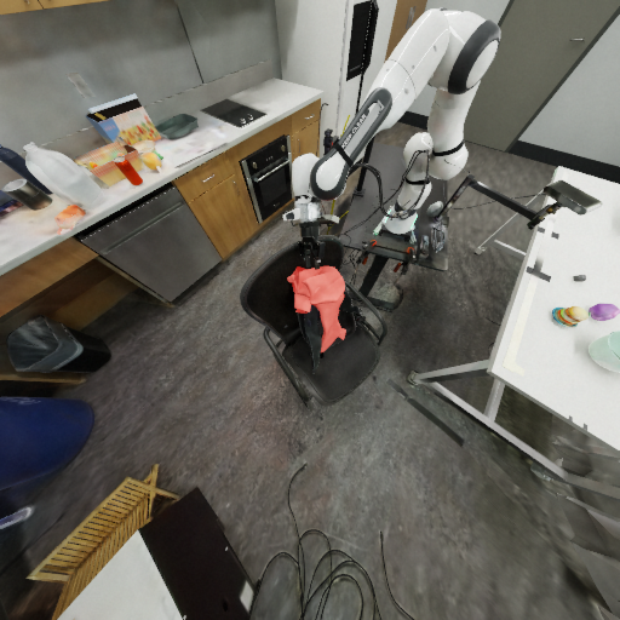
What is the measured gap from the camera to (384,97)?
0.418 metres

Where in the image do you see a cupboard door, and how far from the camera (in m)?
[224, 222], 1.616 m

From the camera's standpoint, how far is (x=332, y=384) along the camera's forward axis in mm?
1001

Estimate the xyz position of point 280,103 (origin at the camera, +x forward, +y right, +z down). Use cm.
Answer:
(157.4, -25.8, -179.4)

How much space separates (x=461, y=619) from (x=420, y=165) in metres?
2.226

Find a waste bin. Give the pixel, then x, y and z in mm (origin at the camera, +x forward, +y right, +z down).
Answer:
(59, 340), at (1185, -1636, 202)

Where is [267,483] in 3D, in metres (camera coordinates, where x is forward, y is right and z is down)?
(1.162, -0.276, 1.115)

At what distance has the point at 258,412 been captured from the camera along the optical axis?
1335mm

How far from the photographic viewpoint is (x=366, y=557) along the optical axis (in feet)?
3.363

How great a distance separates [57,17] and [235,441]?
2568 mm

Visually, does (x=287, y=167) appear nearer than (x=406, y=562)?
No

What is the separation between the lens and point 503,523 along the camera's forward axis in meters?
1.084

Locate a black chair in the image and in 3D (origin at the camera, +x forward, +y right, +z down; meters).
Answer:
(262, 302), at (0.775, -0.205, -0.034)

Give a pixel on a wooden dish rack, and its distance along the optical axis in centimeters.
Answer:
(85, 557), 92.9 centimeters

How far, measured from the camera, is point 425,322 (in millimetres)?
1641

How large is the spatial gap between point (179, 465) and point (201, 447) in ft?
0.506

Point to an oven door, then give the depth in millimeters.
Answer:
(276,174), 1778 millimeters

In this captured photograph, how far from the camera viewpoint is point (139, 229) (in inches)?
45.25

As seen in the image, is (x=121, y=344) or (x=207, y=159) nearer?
(x=207, y=159)

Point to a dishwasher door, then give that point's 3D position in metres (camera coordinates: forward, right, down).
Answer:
(151, 248), at (1.260, -1.100, -0.425)

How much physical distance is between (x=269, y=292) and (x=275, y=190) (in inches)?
63.45

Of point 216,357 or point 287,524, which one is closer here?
point 287,524

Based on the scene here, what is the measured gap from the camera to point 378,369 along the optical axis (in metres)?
1.464
